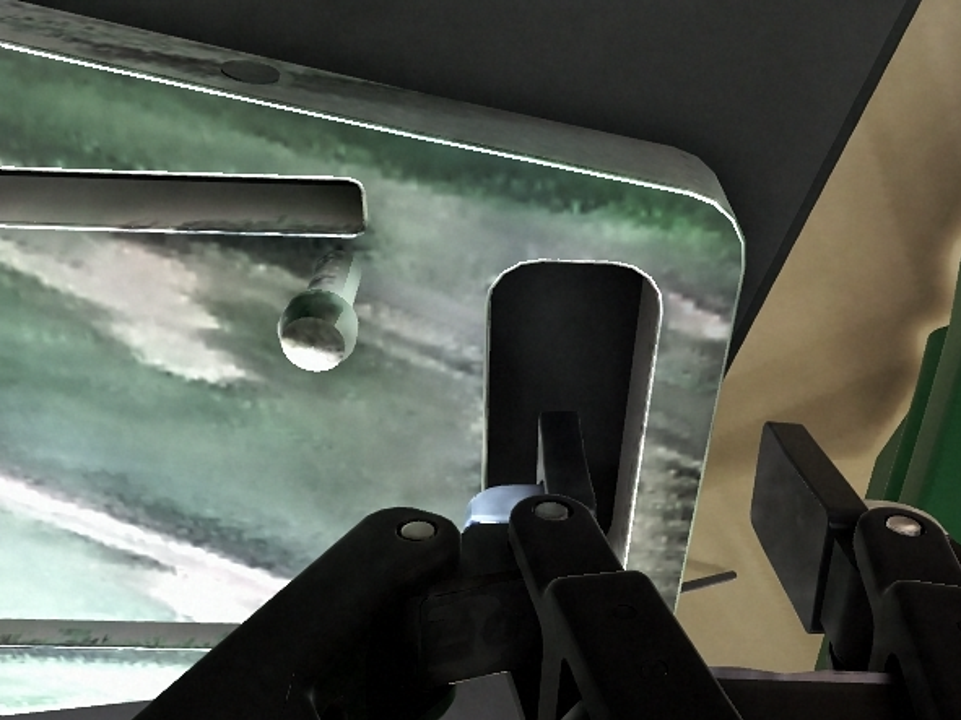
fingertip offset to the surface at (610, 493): left by 0.5 centimeters, then down by 2.4 centimeters, then forward by 3.5 centimeters
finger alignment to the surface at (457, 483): left by 4.0 centimeters, then down by 0.8 centimeters
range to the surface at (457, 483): 18.2 centimeters
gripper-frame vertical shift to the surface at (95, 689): down by 7.3 centimeters
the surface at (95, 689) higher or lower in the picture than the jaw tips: lower
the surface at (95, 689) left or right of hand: left
